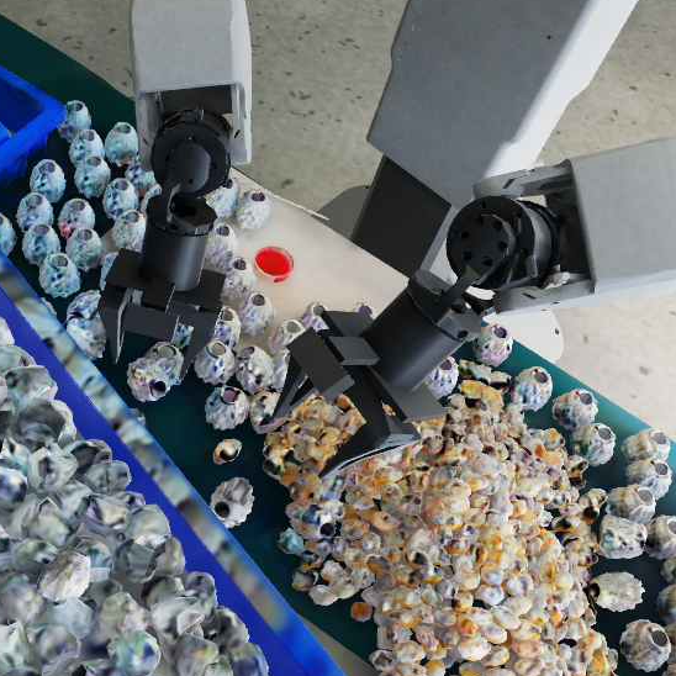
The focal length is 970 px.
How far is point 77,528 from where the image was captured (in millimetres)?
807

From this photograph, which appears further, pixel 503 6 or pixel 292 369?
pixel 503 6

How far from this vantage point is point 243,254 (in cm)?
107.0

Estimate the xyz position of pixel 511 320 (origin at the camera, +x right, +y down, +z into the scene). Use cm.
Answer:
(28.0, -2.8, 163.6)

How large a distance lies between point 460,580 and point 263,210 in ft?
1.52

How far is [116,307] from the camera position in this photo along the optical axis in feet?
2.80

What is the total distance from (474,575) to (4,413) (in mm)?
420

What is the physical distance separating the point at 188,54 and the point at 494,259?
1.049 ft

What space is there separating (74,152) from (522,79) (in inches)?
19.00

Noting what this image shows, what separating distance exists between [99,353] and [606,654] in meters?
0.54

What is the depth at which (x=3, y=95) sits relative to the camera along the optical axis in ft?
3.47

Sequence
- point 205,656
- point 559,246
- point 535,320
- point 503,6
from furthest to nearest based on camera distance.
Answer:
1. point 535,320
2. point 503,6
3. point 205,656
4. point 559,246

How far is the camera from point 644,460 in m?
1.00

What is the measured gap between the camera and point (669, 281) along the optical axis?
25.70 inches

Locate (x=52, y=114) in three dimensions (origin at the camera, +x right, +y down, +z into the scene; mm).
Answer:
(-307, -241, 1029)

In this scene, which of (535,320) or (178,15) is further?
(535,320)

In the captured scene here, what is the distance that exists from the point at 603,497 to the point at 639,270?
15.39 inches

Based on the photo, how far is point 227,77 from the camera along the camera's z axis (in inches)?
31.13

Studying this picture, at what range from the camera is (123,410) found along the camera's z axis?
2.730 feet

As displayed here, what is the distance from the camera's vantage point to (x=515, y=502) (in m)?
0.91

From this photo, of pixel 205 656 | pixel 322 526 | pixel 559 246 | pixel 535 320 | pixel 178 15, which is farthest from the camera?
pixel 535 320

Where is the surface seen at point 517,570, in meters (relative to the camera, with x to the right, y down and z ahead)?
(0.152, 0.200, 0.846)
